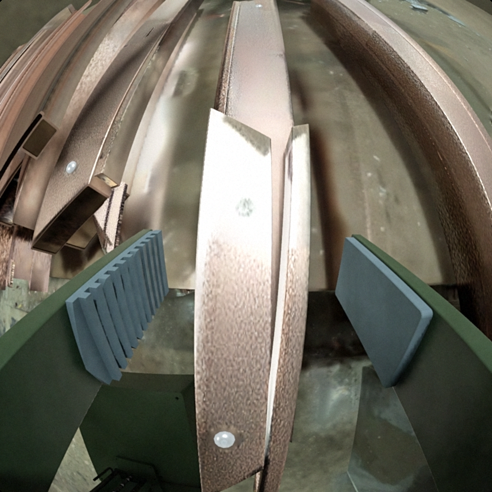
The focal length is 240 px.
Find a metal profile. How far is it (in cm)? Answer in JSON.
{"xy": [132, 128], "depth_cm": 13.9}
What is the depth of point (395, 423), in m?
0.433
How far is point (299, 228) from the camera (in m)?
0.097
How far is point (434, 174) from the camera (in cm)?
12.0
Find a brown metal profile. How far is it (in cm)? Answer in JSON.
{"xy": [48, 113], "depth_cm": 8.6}
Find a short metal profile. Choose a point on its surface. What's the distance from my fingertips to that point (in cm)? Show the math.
Where the fingertips would meet: at (251, 265), depth ≈ 8.2 cm
Short metal profile: at (242, 227), depth ≈ 9.2 cm
Ahead = object depth - fingertip depth = 9.2 - 8.2 = 1.0 cm
Right of the fingertips ≈ -0.3 cm
Down from the fingertips ≈ -1.4 cm
Total distance = √(ahead² + right² + down²) = √(1.0² + (-0.3)² + (-1.4)²) = 1.7 cm
